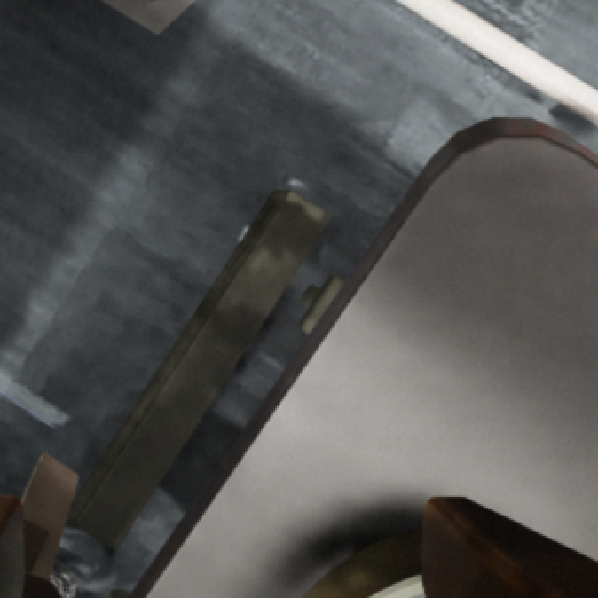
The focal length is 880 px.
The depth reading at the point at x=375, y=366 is 18.9 centimeters.
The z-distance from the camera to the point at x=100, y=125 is 98.7 centimeters.
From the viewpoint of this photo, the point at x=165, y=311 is 102.4 centimeters away.
